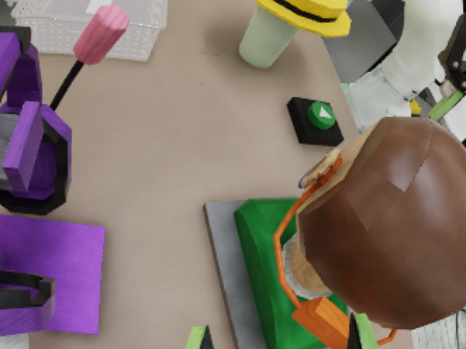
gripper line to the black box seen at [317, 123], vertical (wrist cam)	Up: 8.2 cm.
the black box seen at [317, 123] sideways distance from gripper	Right: 6.4 cm.
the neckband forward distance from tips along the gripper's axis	5.2 cm.
